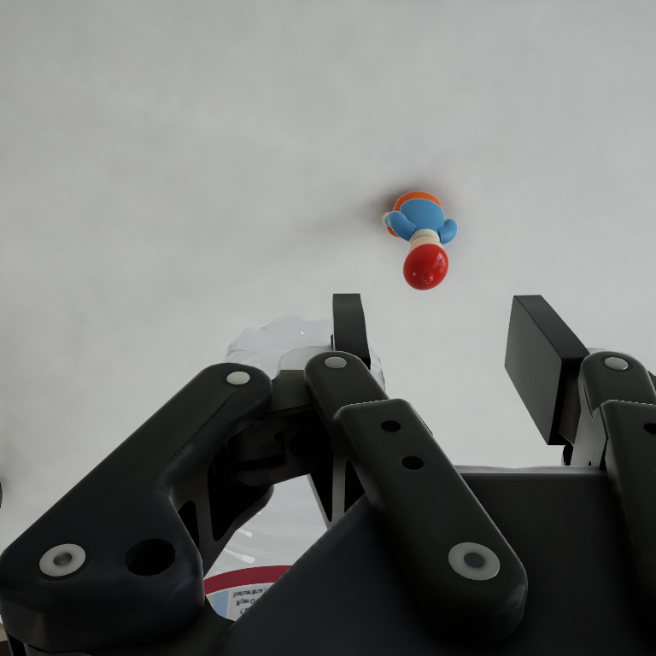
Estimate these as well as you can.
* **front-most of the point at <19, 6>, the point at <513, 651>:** point at <513, 651>
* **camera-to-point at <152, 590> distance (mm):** 74
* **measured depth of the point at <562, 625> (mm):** 71
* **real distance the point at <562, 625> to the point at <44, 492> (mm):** 306
